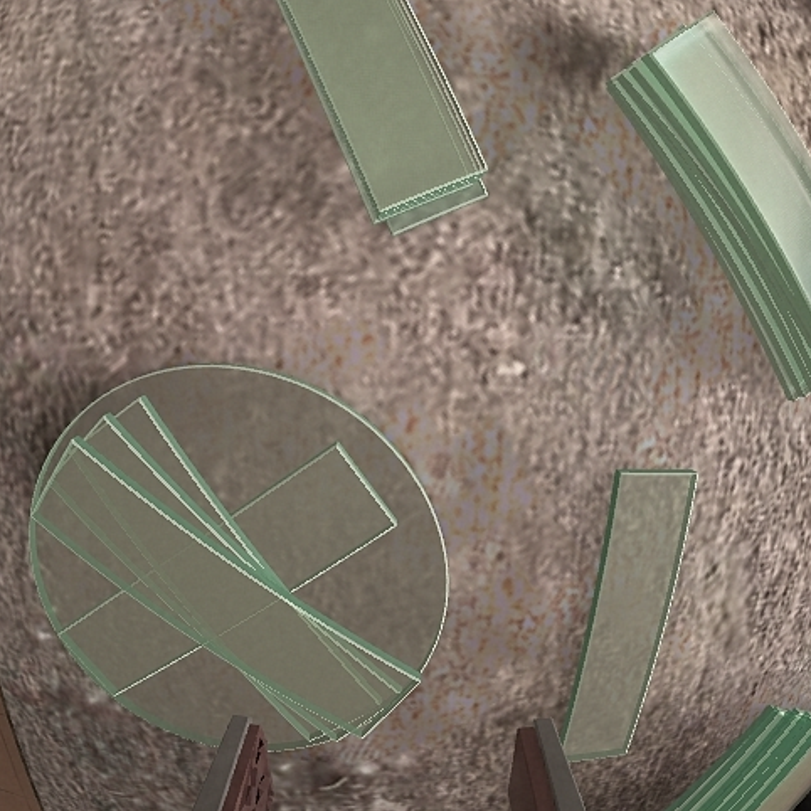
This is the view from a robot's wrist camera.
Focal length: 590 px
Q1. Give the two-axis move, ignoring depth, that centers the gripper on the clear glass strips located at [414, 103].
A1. Right 0.005 meters / up 0.130 meters.

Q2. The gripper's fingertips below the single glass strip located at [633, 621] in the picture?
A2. Yes.

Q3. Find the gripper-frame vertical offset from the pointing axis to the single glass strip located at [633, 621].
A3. Down 0.029 meters.

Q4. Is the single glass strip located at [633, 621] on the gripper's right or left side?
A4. Right.

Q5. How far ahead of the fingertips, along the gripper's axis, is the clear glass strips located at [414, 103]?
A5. Roughly 0.069 meters.

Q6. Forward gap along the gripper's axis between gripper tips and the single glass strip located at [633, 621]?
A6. Roughly 0.086 meters.

